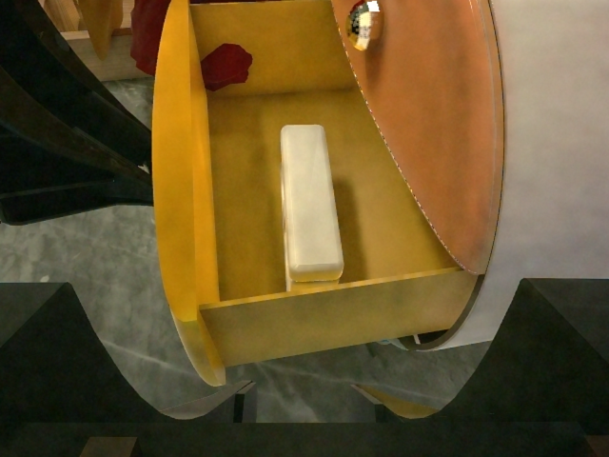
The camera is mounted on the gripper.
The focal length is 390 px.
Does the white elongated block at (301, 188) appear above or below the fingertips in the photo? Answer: In the photo, the white elongated block at (301, 188) is above the fingertips.
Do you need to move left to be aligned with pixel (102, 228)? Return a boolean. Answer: True
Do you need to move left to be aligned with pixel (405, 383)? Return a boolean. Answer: False
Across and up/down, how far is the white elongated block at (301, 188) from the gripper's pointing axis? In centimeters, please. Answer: It's 0.2 cm to the left and 2.7 cm up.
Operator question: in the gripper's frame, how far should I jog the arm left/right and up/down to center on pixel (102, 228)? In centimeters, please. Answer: The in-plane displacement from the gripper axis to pixel (102, 228) amounts to 18.5 cm to the left and 5.6 cm down.
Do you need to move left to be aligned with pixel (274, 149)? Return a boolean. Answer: True
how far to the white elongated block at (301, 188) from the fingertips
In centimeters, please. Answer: 11.0 cm from the fingertips.
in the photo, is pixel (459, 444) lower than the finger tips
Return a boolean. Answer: True.
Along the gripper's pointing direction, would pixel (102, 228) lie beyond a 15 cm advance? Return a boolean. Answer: True
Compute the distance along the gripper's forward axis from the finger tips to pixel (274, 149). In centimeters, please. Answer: 18.2 cm.
